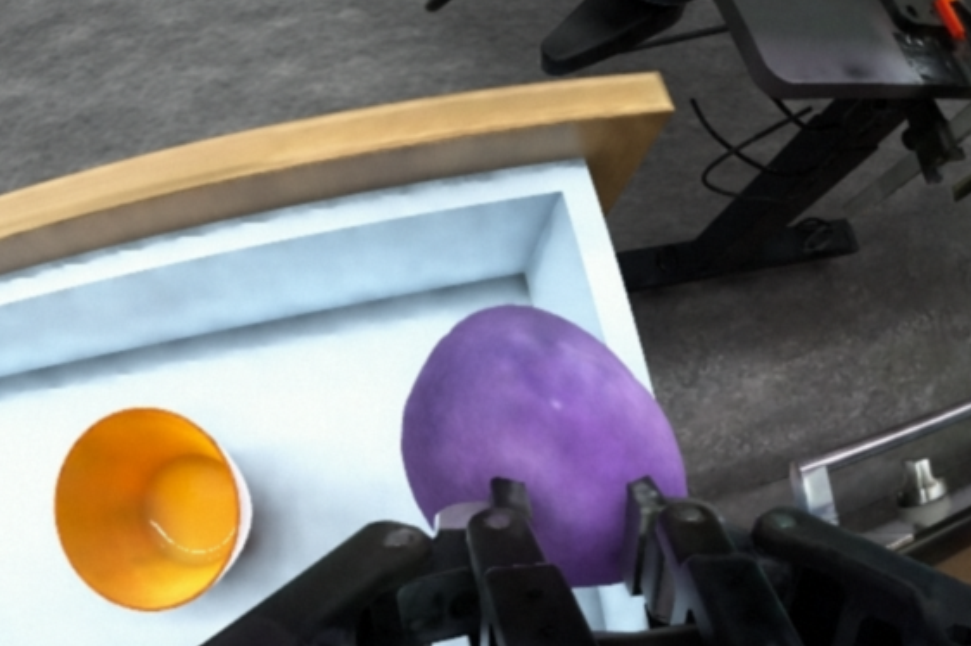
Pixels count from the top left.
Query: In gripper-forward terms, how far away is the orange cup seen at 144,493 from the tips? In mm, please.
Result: Approx. 116mm
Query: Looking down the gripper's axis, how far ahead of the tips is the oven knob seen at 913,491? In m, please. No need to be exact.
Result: Approx. 0.17m
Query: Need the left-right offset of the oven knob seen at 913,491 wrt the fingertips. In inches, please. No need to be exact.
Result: Right 11in
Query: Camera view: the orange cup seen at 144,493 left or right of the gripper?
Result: Left
